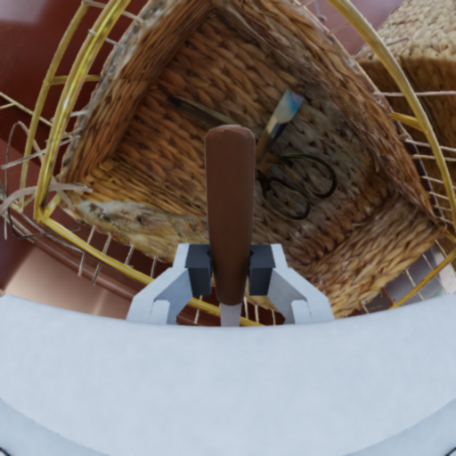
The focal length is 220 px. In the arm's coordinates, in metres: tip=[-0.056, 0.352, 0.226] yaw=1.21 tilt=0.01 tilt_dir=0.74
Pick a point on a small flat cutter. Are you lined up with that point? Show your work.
Small flat cutter: pixel (272, 129)
Going straight down, the gripper lands at: (227, 144)
Gap right in the picture ≈ 0.055 m
Gap up in the picture ≈ 0.025 m
Picture right, in the arm's axes = (cos(yaw), sin(yaw)) = (cos(1.21), sin(1.21)) = (0.353, 0.936)
Picture up, in the arm's axes = (-sin(yaw), cos(yaw)) = (-0.936, 0.353)
Move = gap right * picture right + gap up * picture up = 0.055 * (0.353, 0.936) + 0.025 * (-0.936, 0.353) = (-0.004, 0.060) m
Goal = tip + move = (-0.056, 0.352) + (-0.004, 0.060) = (-0.060, 0.412) m
Distance to move = sqrt((-0.004)^2 + 0.060^2) = 0.060 m
Lined up (within 0.02 m)? 0.060 >= 0.02, so no
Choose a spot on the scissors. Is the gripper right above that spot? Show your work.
Scissors: pixel (280, 159)
Going straight down, the gripper lands at: (227, 144)
Gap right in the picture ≈ 0.068 m
Gap up in the picture ≈ -0.014 m
Picture right, in the arm's axes = (cos(yaw), sin(yaw)) = (cos(1.21), sin(1.21)) = (0.353, 0.936)
Picture up, in the arm's axes = (-sin(yaw), cos(yaw)) = (-0.936, 0.353)
Move = gap right * picture right + gap up * picture up = 0.068 * (0.353, 0.936) + (-0.014) * (-0.936, 0.353) = (0.037, 0.059) m
Goal = tip + move = (-0.056, 0.352) + (0.037, 0.059) = (-0.019, 0.411) m
Distance to move = sqrt(0.037^2 + 0.059^2) = 0.070 m
Lined up (within 0.02 m)? 0.070 >= 0.02, so no
